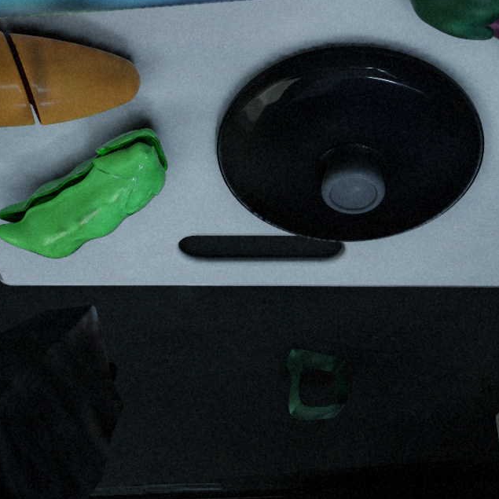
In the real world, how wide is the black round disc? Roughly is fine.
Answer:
0.11 m
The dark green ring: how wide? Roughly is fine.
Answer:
0.03 m
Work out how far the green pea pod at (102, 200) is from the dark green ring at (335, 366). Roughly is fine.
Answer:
0.22 m
